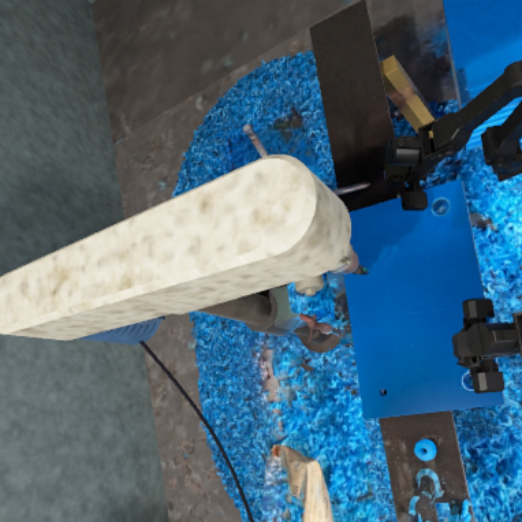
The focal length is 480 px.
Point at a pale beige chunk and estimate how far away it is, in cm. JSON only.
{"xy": [286, 509], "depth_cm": 169.9}
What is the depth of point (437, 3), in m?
1.905
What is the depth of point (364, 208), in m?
1.303
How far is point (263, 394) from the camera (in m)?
1.999
